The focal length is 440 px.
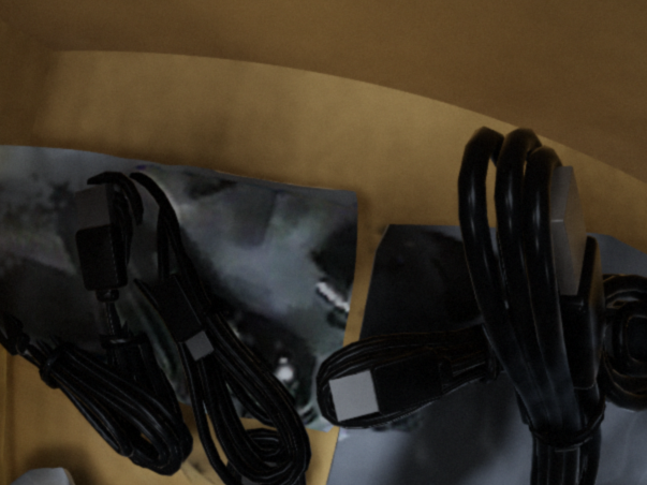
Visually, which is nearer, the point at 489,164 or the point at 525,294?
the point at 525,294

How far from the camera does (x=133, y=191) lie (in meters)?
0.118

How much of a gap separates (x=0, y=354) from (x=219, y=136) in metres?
0.116

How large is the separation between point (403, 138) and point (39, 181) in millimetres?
115

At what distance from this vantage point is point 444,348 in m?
0.120

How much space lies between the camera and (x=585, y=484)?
81mm

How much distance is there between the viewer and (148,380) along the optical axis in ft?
0.405

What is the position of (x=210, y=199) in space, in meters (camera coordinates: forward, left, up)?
(0.120, 0.031, 0.013)

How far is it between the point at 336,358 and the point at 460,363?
0.035m

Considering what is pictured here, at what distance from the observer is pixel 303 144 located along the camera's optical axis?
134mm

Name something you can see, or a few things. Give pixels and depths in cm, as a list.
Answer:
- cable hank (224, 356): 11.4 cm

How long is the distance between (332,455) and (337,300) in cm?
5.4

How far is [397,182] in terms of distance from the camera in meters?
0.135

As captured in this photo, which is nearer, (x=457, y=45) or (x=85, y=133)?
(x=457, y=45)

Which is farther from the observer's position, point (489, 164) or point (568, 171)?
point (489, 164)

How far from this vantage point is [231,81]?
5.24 inches

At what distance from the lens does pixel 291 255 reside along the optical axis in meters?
0.124

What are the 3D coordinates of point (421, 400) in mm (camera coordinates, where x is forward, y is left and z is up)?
(113, -27, -42)
